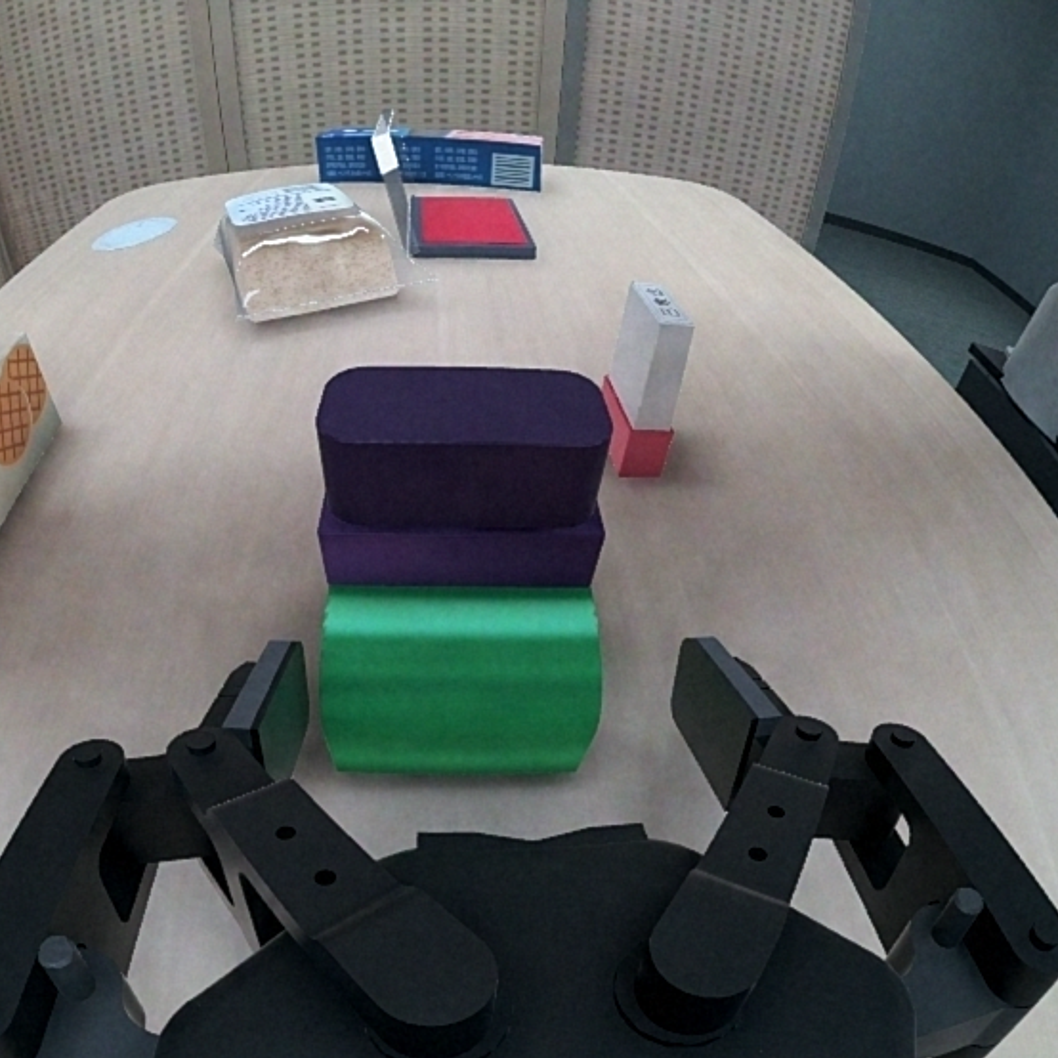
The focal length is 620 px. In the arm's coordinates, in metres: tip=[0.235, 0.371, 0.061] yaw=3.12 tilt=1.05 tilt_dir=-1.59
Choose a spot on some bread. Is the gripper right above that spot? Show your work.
Bread: pixel (310, 260)
Going straight down, the gripper lands at: (485, 718)
Gap right in the image: about -0.081 m
Gap up in the image: about 0.230 m
Image right, in the arm's axes = (cos(yaw), sin(yaw)) = (cos(3.12), sin(3.12)) = (-1.000, 0.022)
Image up, in the arm's axes = (-sin(yaw), cos(yaw)) = (-0.022, -1.000)
Move = gap right * image right + gap up * image up = -0.081 * (-1.000, 0.022) + 0.230 * (-0.022, -1.000) = (0.076, -0.232) m
Goal = tip + move = (0.235, 0.371) + (0.076, -0.232) = (0.311, 0.139) m
Length of the move = sqrt(0.076^2 + (-0.232)^2) = 0.244 m
Lined up (within 0.02 m)? 0.244 >= 0.02, so no
